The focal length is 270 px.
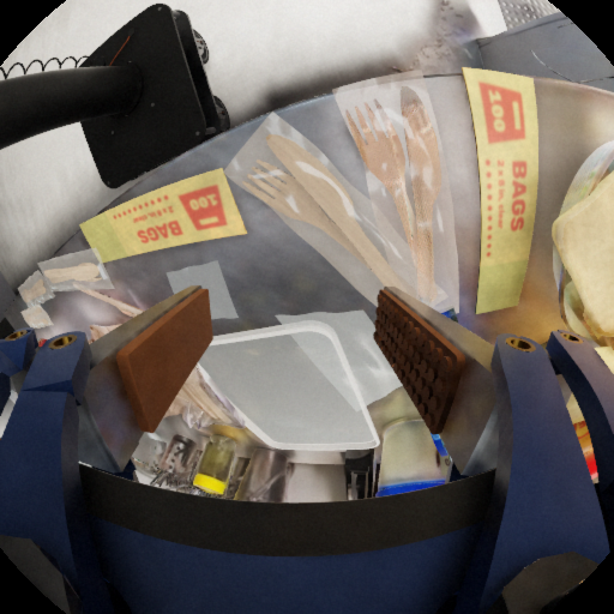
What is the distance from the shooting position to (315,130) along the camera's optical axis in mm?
141

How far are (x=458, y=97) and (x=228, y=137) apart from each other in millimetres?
150

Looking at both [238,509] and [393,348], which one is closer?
[238,509]

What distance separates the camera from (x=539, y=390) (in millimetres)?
23

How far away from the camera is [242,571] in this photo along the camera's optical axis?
1.2 cm

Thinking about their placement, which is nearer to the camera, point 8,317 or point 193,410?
point 193,410

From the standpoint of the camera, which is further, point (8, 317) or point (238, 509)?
point (8, 317)

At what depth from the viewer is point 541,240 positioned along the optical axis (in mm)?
152

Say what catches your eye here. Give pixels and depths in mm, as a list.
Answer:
- wooden cutlery (408,194): 150 mm
- yellow paper packet (501,102): 99 mm

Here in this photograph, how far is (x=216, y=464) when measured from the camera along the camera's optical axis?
0.439 metres

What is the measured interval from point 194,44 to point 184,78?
16.2 centimetres

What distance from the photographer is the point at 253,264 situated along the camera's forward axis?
0.214 meters

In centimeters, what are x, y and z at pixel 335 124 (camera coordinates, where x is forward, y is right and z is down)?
(13.6, 1.7, -11.1)

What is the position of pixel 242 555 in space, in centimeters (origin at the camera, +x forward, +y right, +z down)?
(1.3, -0.5, 1.8)

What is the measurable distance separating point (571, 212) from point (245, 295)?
0.824ft

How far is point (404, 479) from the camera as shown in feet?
0.895

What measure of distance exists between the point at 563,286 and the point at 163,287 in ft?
1.105

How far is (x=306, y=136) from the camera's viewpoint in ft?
0.472
